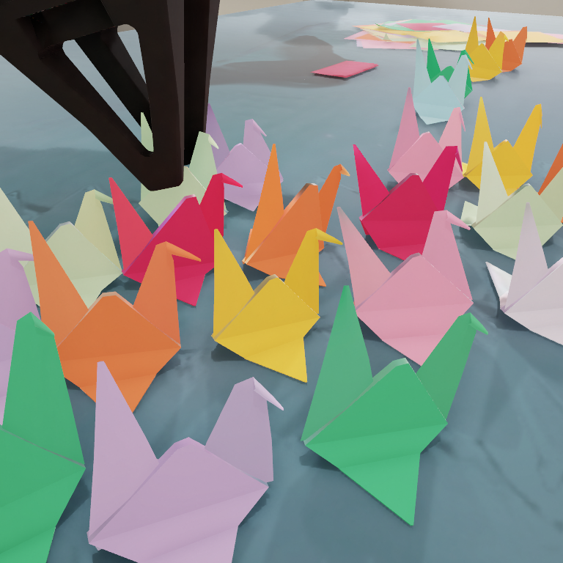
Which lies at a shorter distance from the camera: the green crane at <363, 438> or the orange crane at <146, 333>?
the green crane

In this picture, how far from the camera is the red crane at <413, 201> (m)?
0.226 metres

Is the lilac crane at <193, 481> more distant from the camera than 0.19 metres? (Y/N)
N

